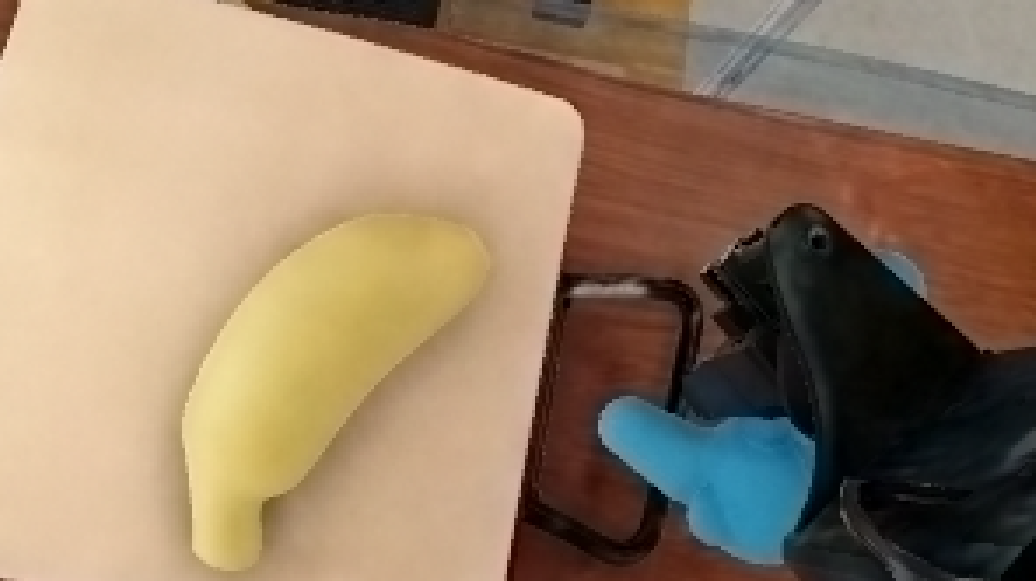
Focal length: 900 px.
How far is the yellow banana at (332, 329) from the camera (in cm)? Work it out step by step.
True span: about 8.3 cm
Endpoints: (192, 499), (425, 217)
Span in the image = sqrt((425 - 192)^2 + (499 - 217)^2) = 366 px
Depth = focal length * true span / span in the image = 900 * 8.3 / 366 = 20.4 cm
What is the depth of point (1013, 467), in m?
0.106
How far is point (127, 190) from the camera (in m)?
0.226
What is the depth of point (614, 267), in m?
0.357
